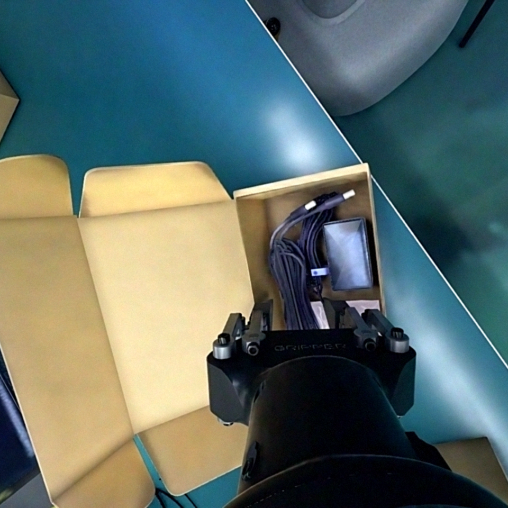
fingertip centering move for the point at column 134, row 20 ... Left 16.2 cm / up 27.0 cm.
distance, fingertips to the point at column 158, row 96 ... 25.1 cm.
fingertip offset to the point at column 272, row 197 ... Left 2.2 cm / up 9.2 cm / forward 2.2 cm.
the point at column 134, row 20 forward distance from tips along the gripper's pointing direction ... 6.7 cm.
